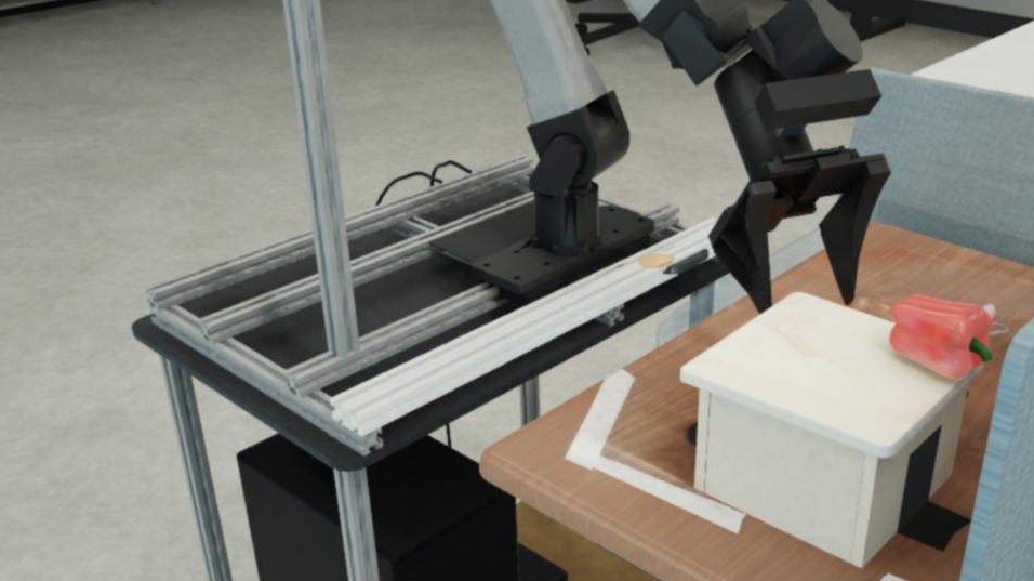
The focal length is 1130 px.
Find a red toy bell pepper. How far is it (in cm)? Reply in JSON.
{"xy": [948, 350], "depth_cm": 73.0}
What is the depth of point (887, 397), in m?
0.72
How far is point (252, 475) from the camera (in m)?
1.18
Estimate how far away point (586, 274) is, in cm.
109.1
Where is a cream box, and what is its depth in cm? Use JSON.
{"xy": [839, 438], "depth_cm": 69.4}
